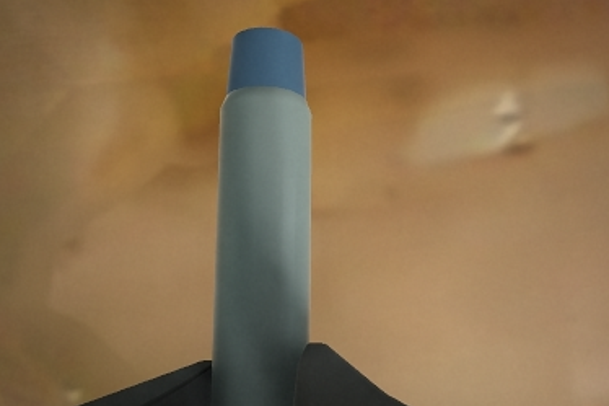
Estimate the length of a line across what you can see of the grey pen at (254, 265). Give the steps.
Actual size ≈ 1.3 cm
Endpoints: (215, 264), (310, 267)
Size in pixels = √((310 - 215)² + (267 - 264)²) = 95 px
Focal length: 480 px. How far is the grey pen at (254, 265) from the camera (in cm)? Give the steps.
Distance from the camera = focal length × actual size / size in pixels = 480 × 1.3 / 95 = 6.6 cm
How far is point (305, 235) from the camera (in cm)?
6.6
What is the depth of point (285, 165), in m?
0.065
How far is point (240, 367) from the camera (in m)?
0.060
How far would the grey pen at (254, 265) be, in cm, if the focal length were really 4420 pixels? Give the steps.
Distance from the camera = focal length × actual size / size in pixels = 4420 × 1.3 / 95 = 60.5 cm
